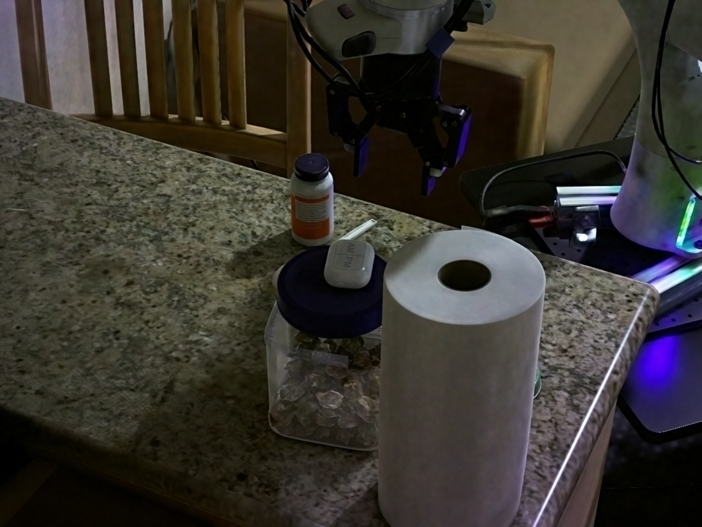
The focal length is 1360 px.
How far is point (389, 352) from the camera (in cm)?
115.7
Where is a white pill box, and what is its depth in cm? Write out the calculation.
Location: (356, 270)
Edge pixels: (326, 260), (372, 267)
Size in pixels = sqrt((372 - 326)**2 + (267 - 260)**2) = 47 px
Actual size ~ 4.4 cm
Distance = focal length * actual size / size in pixels = 1360 * 4.4 / 47 = 127.3 cm
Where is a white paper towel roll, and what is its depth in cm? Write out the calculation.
Location: (430, 410)
Edge pixels: (380, 374), (535, 380)
Size in pixels = sqrt((535 - 380)**2 + (380 - 374)**2) = 155 px
Actual size ~ 13.4 cm
Distance = focal length * actual size / size in pixels = 1360 * 13.4 / 155 = 117.6 cm
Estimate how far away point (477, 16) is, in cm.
127.6
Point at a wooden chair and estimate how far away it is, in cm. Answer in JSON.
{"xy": [158, 122], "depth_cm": 226.2}
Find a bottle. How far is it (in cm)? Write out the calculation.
Location: (312, 211)
Edge pixels: (291, 208), (333, 208)
Size in pixels = 333 - 291 = 42 px
Actual size ~ 4.9 cm
Distance = focal length * actual size / size in pixels = 1360 * 4.9 / 42 = 158.7 cm
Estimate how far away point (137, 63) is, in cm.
270.1
